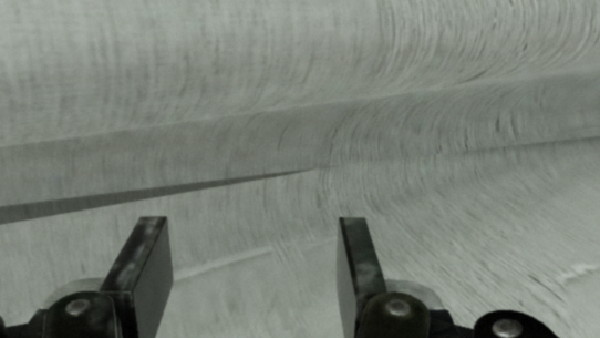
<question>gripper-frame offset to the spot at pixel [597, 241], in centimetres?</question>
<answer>21.4 cm right / 10.0 cm down / 18.1 cm forward</answer>
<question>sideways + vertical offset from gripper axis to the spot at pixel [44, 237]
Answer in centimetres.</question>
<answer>10.8 cm left / 5.4 cm down</answer>
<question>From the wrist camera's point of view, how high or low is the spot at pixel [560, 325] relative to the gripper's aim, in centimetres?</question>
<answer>10.9 cm down</answer>
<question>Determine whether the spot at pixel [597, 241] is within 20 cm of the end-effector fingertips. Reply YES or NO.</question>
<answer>NO</answer>
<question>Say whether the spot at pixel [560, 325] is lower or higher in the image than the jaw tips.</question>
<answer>lower</answer>
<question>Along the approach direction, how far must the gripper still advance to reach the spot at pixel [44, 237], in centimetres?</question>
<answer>10.2 cm</answer>
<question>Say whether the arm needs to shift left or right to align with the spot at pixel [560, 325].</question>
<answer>right</answer>
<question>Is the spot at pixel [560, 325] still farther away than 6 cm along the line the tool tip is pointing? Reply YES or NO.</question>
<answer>YES</answer>
